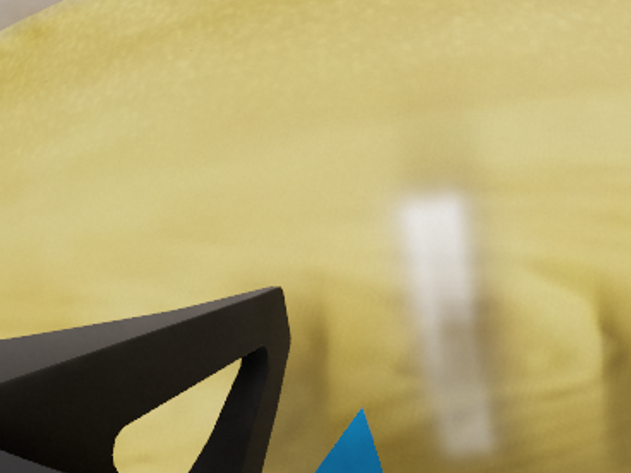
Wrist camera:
Estimate the camera's range to point (191, 451). Tell me briefly.
From where the picture was taken, point (191, 451) is about 15.8 cm away.
Estimate the camera's range to point (623, 163). Tell me briefly.
From where the picture was taken, point (623, 163) is about 14.1 cm away.
Estimate the camera's range to point (498, 88). Tell me briefly.
From where the picture was taken, point (498, 88) is about 15.7 cm away.
